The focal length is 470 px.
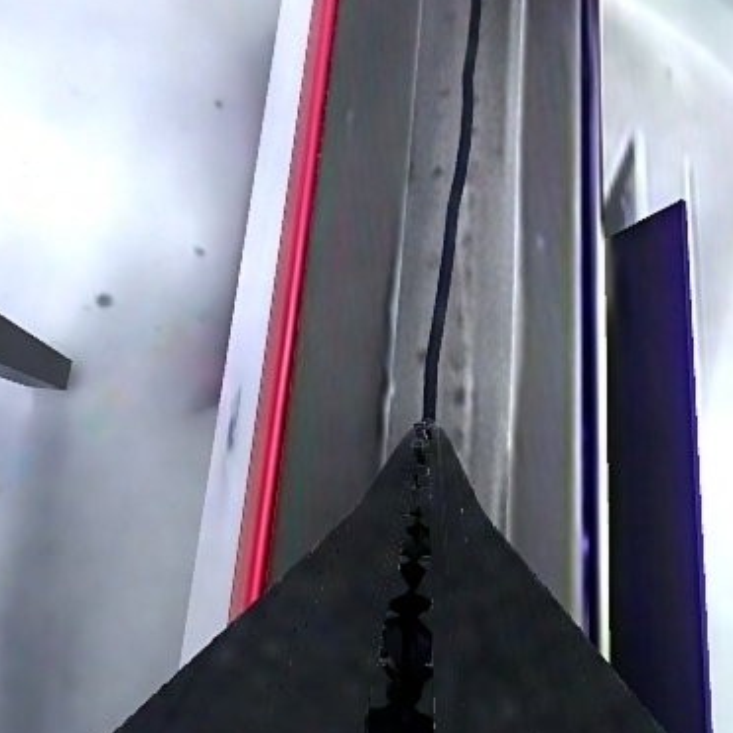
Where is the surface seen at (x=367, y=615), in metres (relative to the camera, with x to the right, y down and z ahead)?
(0.001, 0.023, 0.044)

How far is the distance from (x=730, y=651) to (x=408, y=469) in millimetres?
105

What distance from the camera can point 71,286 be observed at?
75.8 centimetres

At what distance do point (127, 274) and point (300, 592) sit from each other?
821 mm

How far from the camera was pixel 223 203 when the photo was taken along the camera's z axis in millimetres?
838

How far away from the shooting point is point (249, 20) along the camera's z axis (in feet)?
2.970

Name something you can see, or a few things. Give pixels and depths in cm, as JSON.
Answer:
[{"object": "industrial machine", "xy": [300, 205], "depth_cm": 14.9}]

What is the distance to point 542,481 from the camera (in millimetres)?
96

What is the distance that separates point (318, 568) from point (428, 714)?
0.064ft

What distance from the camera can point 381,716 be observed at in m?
0.035

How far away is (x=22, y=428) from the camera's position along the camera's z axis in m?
0.715

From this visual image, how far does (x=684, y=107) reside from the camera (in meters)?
0.131

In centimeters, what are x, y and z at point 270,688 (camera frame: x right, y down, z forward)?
(-0.6, 2.5, 3.7)

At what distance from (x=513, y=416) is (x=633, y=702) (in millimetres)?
73

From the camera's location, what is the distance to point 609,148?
0.118 m
